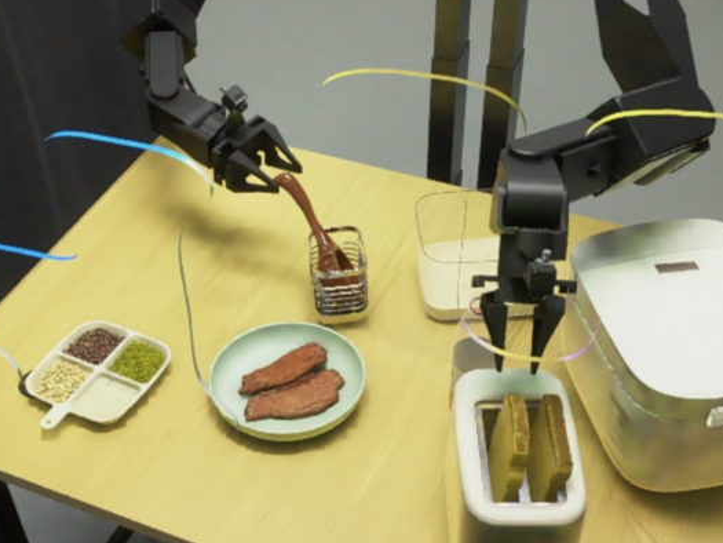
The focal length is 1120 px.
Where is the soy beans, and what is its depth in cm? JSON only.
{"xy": [55, 383], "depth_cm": 151.6}
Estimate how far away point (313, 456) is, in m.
1.421
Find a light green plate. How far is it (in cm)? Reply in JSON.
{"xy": [252, 356], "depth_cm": 154.1}
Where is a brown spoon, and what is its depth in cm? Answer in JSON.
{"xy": [335, 255], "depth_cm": 155.1}
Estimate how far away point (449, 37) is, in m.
1.822
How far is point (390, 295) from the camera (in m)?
1.631
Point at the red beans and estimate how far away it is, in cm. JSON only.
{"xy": [91, 352], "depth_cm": 154.7}
